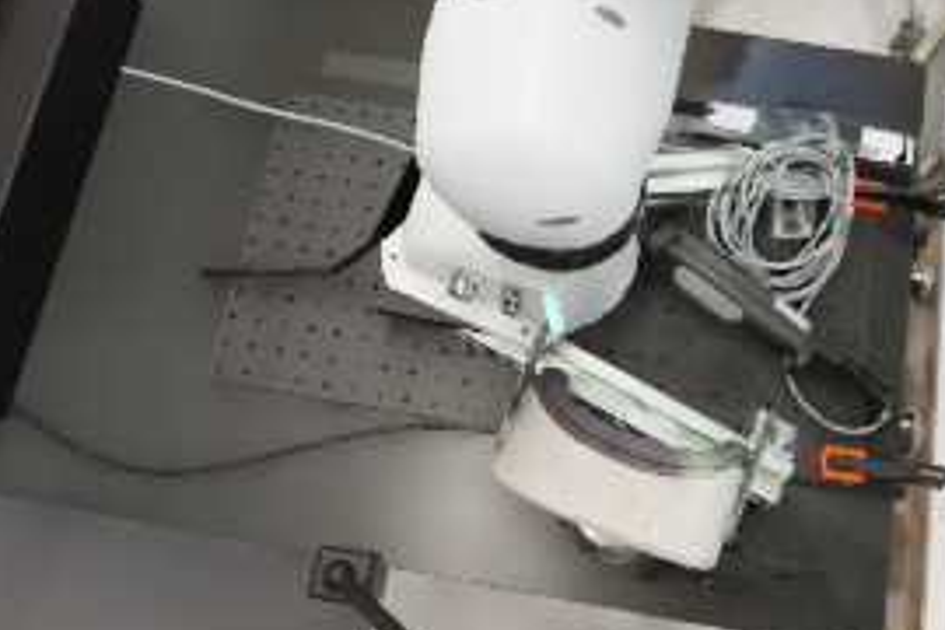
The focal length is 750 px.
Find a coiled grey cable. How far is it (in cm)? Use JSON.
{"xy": [834, 253], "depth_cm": 69.6}
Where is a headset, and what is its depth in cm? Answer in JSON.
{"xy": [558, 467], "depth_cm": 52.7}
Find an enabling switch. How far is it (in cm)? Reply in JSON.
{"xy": [663, 243], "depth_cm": 67.4}
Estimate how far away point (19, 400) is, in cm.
69.6
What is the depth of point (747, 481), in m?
0.538
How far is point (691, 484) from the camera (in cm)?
51.9
